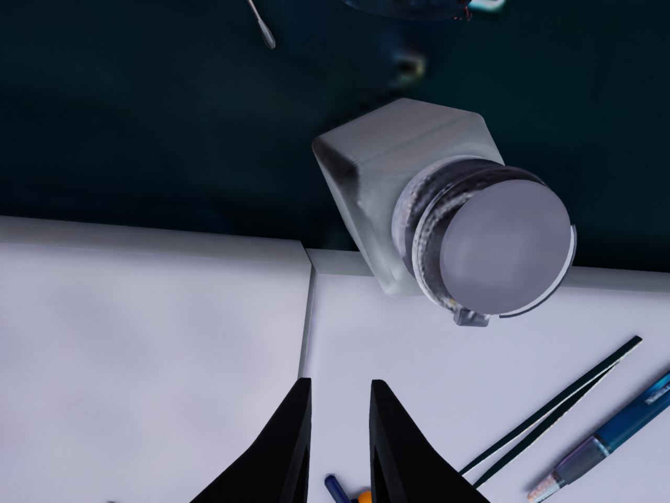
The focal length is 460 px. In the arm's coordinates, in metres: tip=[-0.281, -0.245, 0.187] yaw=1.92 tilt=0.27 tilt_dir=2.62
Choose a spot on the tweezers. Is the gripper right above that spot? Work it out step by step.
Tweezers: at (573, 395)
Spot straight below the gripper: (297, 276)
Error right in the picture ≈ 0.146 m
Error up in the picture ≈ -0.072 m
Picture right, in the arm's axes = (cos(yaw), sin(yaw)) = (cos(1.92), sin(1.92)) = (-0.342, 0.940)
Picture up, in the arm's axes = (-sin(yaw), cos(yaw)) = (-0.940, -0.342)
Move = error right × picture right + error up × picture up = 0.146 × (-0.342, 0.940) + (-0.072) × (-0.940, -0.342) = (0.018, 0.162) m
Target = tip + move = (-0.281, -0.245) + (0.018, 0.162) = (-0.263, -0.083) m
Length of the move = √(0.018² + 0.162²) = 0.163 m
Lined up (within 0.02 m)? 0.163 ≥ 0.02, so no
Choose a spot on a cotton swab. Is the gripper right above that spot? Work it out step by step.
Cotton swab: at (265, 30)
Spot straight below the gripper: (297, 276)
Error right in the picture ≈ -0.008 m
Error up in the picture ≈ 0.104 m
Picture right, in the arm's axes = (cos(yaw), sin(yaw)) = (cos(1.92), sin(1.92)) = (-0.342, 0.940)
Picture up, in the arm's axes = (-sin(yaw), cos(yaw)) = (-0.940, -0.342)
Move = error right × picture right + error up × picture up = -0.008 × (-0.342, 0.940) + 0.104 × (-0.940, -0.342) = (-0.095, -0.043) m
Target = tip + move = (-0.281, -0.245) + (-0.095, -0.043) = (-0.376, -0.288) m
Length of the move = √((-0.095)² + (-0.043)²) = 0.104 m
Lined up (within 0.02 m)? 0.104 ≥ 0.02, so no
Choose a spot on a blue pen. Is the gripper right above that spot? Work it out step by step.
Blue pen: at (643, 407)
Spot straight below the gripper: (297, 276)
Error right in the picture ≈ 0.183 m
Error up in the picture ≈ -0.078 m
Picture right, in the arm's axes = (cos(yaw), sin(yaw)) = (cos(1.92), sin(1.92)) = (-0.342, 0.940)
Picture up, in the arm's axes = (-sin(yaw), cos(yaw)) = (-0.940, -0.342)
Move = error right × picture right + error up × picture up = 0.183 × (-0.342, 0.940) + (-0.078) × (-0.940, -0.342) = (0.011, 0.199) m
Target = tip + move = (-0.281, -0.245) + (0.011, 0.199) = (-0.270, -0.046) m
Length of the move = √(0.011² + 0.199²) = 0.199 m
Lined up (within 0.02 m)? 0.199 ≥ 0.02, so no
